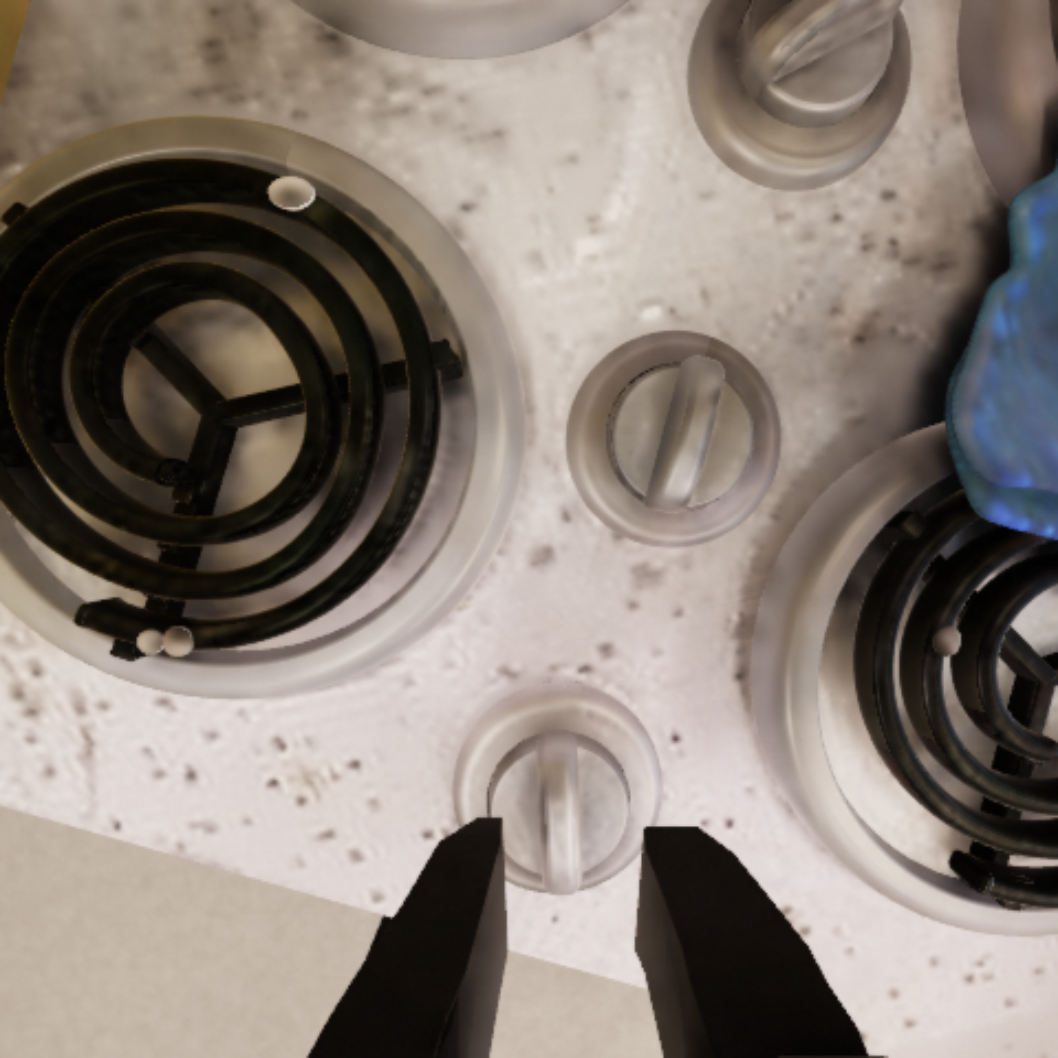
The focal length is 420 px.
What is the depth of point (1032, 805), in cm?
9.5
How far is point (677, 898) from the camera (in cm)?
6.2
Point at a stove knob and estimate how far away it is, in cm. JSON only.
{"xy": [556, 776], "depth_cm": 9.4}
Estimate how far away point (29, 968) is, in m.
0.72
